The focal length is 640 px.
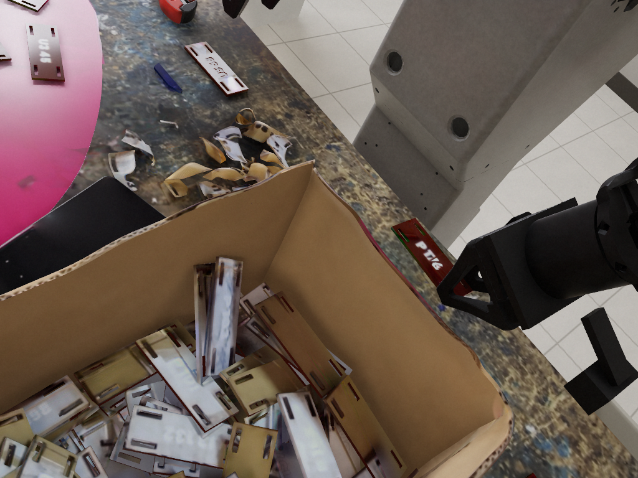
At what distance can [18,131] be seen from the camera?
551 mm

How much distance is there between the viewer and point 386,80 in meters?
0.81

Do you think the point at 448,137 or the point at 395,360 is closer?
the point at 395,360

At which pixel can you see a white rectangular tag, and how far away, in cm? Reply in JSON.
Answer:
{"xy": [198, 46], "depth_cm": 70.2}

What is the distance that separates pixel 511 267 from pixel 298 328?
0.15m

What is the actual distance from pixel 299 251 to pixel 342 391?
0.11 metres

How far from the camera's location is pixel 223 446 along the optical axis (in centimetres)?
40.8

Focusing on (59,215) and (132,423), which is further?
(59,215)

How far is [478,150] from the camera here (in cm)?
76.4

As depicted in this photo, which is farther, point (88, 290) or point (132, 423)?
point (132, 423)

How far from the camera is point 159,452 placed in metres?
0.39

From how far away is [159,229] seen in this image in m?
0.36

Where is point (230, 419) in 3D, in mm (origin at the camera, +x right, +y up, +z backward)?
(-63, -128, -454)

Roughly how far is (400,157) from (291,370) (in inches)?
20.72

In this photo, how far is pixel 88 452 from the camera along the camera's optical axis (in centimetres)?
38.8

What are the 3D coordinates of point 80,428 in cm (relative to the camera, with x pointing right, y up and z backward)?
(-15.5, -12.3, -41.4)

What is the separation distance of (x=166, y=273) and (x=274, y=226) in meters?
0.09

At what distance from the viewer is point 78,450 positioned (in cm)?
39.0
